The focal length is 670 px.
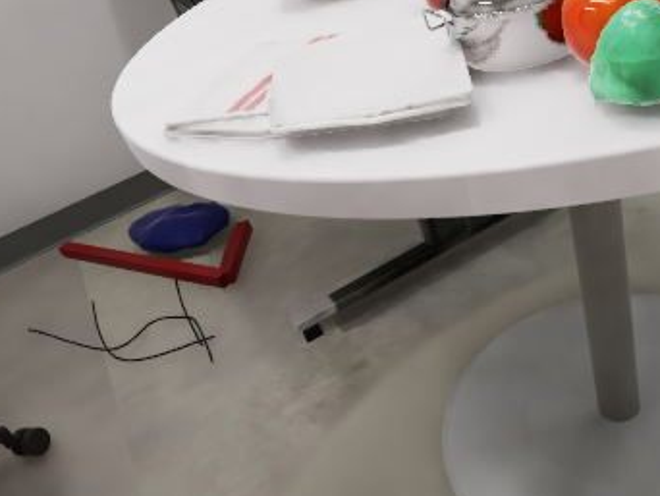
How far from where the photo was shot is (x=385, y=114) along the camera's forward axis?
1.247ft

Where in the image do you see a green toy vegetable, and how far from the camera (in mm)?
[637,55], 299 mm

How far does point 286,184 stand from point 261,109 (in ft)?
0.30

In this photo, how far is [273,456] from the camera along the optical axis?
4.065 ft

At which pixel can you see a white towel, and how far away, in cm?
[269,80], 51.6 cm

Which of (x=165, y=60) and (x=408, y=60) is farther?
(x=165, y=60)

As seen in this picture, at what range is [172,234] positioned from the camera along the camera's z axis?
1977 mm

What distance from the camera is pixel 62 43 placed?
2166 mm

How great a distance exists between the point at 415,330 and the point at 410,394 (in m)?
0.18

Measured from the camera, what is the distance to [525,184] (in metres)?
0.32

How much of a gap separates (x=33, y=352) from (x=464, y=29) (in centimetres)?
170.5

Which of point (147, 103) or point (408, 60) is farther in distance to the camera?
point (147, 103)

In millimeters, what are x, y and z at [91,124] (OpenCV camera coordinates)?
(-715, -372, 2274)

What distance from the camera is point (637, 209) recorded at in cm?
145.4

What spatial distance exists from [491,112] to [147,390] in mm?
1322

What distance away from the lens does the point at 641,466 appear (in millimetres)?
909

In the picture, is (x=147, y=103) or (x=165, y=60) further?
(x=165, y=60)

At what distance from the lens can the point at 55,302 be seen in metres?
2.04

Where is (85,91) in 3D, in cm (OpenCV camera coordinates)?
(-71.6, -46.3, 223.4)
